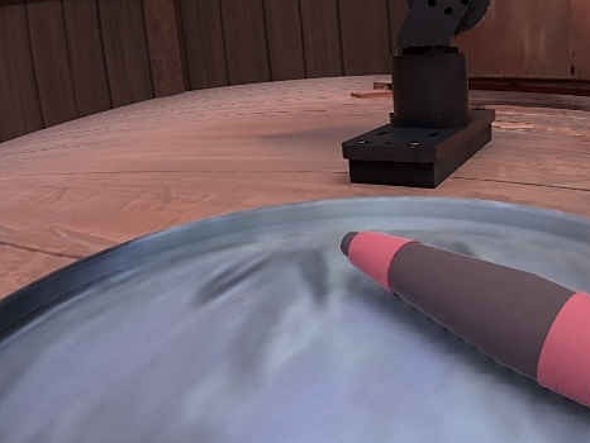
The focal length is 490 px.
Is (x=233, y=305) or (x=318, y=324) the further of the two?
(x=233, y=305)

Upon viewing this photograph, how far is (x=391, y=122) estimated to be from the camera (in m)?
0.388

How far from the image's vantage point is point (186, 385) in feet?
0.466

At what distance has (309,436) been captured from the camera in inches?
4.51

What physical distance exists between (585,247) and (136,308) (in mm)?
200

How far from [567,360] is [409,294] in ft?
0.187

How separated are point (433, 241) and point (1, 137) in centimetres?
166.7

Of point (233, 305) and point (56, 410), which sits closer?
point (56, 410)

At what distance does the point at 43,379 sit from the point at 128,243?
0.102 m

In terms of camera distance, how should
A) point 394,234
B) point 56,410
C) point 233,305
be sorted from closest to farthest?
point 56,410, point 233,305, point 394,234

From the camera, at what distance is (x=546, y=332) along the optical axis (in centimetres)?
10.8

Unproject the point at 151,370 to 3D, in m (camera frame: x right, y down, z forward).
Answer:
(-0.048, 0.047, 0.152)

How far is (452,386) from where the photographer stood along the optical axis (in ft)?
0.408

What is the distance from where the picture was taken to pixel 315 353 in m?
0.149

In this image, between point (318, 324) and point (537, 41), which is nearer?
point (318, 324)

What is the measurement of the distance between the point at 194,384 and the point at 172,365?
15 millimetres

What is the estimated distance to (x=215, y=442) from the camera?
117 millimetres

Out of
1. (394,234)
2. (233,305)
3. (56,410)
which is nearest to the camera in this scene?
(56,410)

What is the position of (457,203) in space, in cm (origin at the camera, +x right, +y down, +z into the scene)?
(8.4, -1.0, 24.5)

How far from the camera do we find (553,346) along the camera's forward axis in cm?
10.5

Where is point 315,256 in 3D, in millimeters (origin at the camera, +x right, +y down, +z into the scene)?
(9, 16, 223)

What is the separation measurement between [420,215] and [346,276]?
76mm

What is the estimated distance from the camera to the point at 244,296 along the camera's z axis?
0.194m
